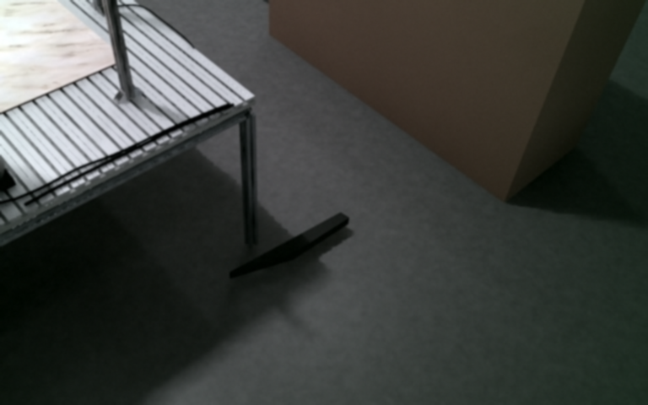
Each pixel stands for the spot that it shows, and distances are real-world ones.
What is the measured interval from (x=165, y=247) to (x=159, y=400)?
24.78 inches

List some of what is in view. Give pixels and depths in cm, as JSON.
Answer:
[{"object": "dark bar", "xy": [267, 261], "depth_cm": 242.0}]

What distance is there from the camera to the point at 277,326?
232.7 centimetres

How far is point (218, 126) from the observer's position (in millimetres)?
1984

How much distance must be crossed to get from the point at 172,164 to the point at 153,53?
0.771m

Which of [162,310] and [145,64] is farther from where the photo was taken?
[162,310]

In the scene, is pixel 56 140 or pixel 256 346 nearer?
pixel 56 140

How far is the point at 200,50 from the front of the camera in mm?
3402

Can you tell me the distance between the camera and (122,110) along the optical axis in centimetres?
194.9

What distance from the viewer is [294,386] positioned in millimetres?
2180

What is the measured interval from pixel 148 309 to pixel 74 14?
1.064m

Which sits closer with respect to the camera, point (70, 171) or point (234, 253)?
point (70, 171)

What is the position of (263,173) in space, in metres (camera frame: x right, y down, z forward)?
(-0.262, -0.127, 2.833)

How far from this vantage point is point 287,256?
244.9cm

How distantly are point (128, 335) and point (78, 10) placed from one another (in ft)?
3.766

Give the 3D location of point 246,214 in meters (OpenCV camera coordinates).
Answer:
(-0.289, 0.046, 2.440)

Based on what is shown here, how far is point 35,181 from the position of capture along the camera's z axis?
5.683ft

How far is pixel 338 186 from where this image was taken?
2807 mm
